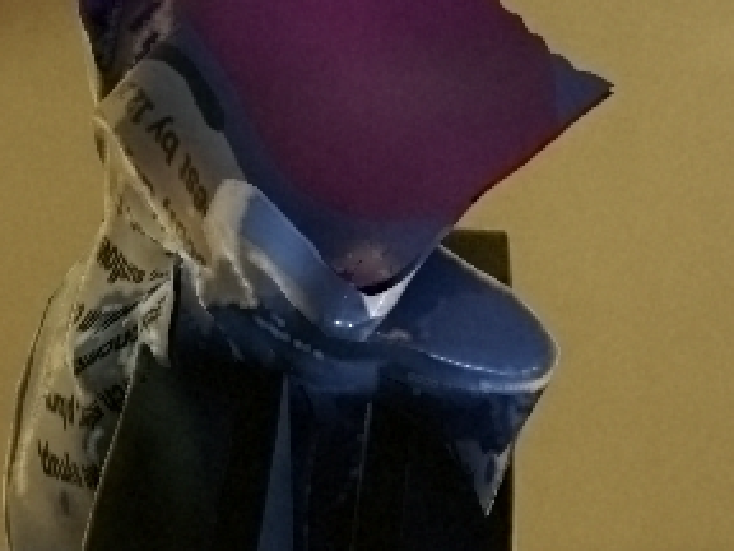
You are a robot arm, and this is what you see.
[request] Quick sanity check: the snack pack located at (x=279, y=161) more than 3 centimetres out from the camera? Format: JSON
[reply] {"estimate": true}
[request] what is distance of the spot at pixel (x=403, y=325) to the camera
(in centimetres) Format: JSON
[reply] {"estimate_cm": 7.7}
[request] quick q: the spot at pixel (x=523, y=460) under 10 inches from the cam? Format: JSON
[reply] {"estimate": true}
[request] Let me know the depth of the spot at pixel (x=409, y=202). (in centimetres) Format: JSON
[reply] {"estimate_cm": 7.8}
